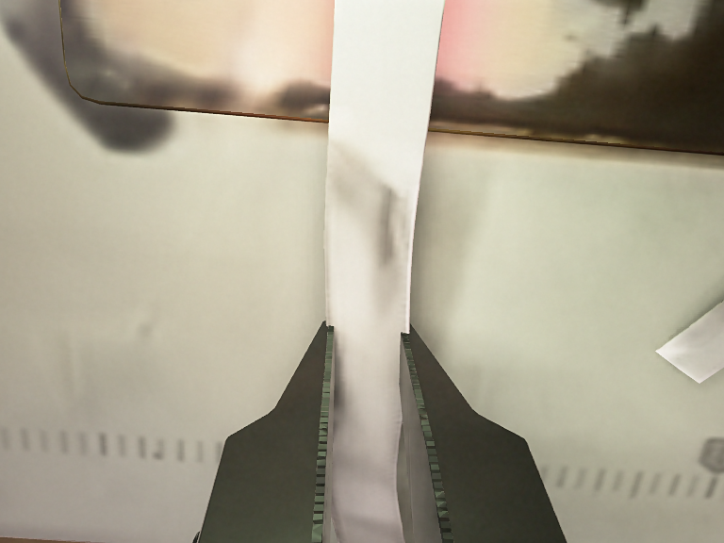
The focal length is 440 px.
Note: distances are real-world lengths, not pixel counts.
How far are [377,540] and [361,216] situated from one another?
0.250 ft

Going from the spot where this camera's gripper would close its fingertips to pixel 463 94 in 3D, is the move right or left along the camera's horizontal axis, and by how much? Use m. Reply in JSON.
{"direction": "right", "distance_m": 0.020}

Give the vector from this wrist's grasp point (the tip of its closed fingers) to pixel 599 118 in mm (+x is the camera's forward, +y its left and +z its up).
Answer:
(1, -49, 43)

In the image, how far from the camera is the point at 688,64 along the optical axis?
0.297 ft

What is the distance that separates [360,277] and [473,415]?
31 millimetres

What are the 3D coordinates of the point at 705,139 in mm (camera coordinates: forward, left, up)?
(95, -72, 28)

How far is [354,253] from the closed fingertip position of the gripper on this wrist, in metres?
0.02

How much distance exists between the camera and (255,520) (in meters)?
0.05

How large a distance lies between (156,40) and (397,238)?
2.48 inches

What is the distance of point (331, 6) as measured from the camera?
0.281 ft

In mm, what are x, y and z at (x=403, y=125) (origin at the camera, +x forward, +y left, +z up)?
(70, -6, 23)

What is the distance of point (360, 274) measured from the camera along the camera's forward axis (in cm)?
8.0

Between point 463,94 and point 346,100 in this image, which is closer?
point 346,100

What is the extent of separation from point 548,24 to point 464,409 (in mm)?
76

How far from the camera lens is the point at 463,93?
9.1 centimetres

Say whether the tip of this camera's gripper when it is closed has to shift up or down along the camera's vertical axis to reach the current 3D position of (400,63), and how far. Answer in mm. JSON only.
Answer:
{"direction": "up", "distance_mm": 43}

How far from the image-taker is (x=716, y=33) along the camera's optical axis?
0.09m

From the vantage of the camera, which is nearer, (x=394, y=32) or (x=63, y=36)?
(x=394, y=32)

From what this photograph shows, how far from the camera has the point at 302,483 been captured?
51 millimetres

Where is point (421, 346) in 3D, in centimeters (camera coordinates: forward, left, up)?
(7.8, -1.1, -1.3)

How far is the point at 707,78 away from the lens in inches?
3.59

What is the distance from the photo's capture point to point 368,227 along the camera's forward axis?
0.254 feet

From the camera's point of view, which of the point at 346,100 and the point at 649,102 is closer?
the point at 346,100

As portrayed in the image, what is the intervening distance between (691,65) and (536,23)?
3.3 cm
